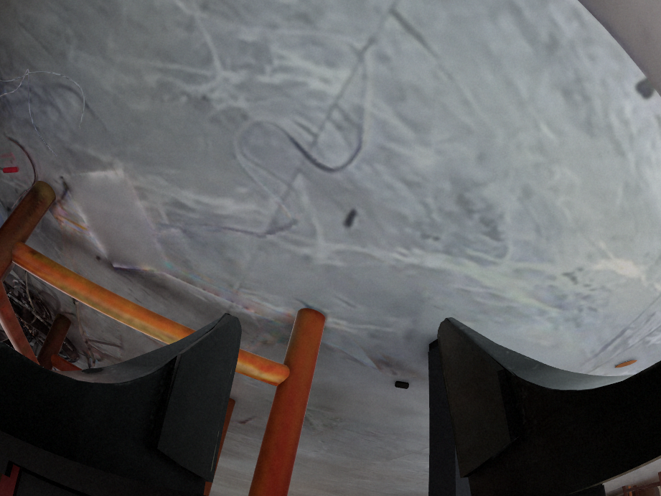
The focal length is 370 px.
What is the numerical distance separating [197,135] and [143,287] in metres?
0.278

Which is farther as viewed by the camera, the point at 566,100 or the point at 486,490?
the point at 566,100

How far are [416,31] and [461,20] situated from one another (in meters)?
0.034

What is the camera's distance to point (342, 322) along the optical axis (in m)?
0.467

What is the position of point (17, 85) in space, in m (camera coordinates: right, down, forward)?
(-0.342, -0.174, 0.269)

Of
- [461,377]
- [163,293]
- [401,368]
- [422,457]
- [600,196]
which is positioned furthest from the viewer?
[422,457]

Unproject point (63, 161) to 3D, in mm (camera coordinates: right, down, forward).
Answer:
(-307, -97, 337)

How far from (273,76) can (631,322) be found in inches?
22.62

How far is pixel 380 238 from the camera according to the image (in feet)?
1.182

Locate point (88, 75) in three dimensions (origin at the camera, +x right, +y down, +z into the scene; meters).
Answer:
(-0.226, -0.159, 0.264)

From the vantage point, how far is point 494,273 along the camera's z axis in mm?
374

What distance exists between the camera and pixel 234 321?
5.61 inches

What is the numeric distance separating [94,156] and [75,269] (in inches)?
9.73

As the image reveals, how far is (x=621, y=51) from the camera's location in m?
0.194

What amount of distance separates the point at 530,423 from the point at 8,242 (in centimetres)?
46.6

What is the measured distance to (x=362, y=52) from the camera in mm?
239

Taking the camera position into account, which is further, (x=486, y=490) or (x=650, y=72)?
(x=650, y=72)

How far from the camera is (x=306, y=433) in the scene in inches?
32.49

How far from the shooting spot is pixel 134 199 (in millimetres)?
364

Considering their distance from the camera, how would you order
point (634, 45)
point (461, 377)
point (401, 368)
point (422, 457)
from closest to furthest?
point (461, 377), point (634, 45), point (401, 368), point (422, 457)

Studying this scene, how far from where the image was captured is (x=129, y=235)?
40.5 centimetres

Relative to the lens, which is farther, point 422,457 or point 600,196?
point 422,457

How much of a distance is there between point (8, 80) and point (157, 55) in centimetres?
21.4
